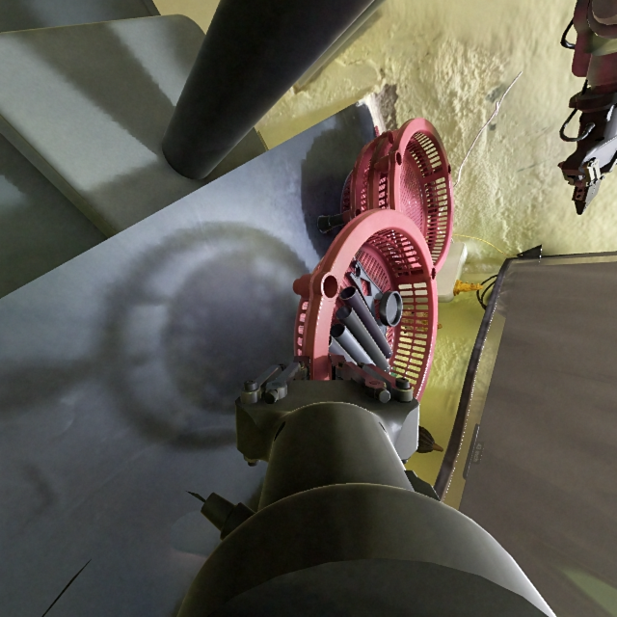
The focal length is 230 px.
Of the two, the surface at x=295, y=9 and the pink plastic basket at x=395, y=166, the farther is the pink plastic basket at x=395, y=166.
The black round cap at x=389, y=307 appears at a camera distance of 14.3 inches.
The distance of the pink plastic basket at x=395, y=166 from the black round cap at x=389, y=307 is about 9.1 inches.
